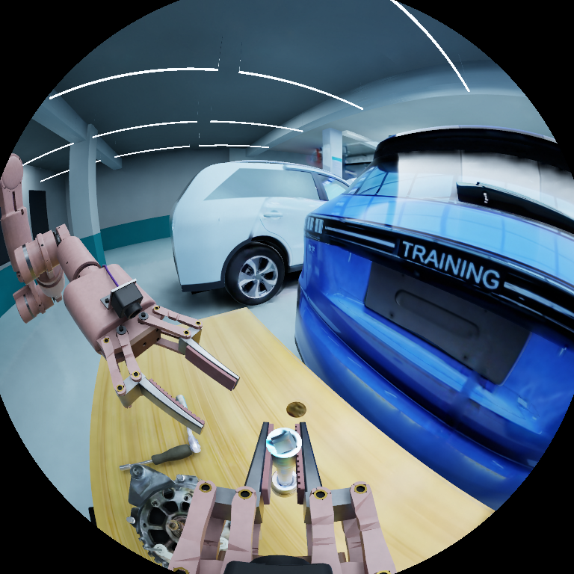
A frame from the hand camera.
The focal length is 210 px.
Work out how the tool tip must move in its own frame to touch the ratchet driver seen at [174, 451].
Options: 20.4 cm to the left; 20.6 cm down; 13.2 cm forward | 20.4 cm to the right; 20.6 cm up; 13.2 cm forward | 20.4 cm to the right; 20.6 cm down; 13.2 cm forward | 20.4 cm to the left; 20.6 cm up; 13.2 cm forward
20.4 cm to the left; 20.6 cm down; 13.2 cm forward
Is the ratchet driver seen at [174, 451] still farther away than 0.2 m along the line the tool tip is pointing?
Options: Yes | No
No
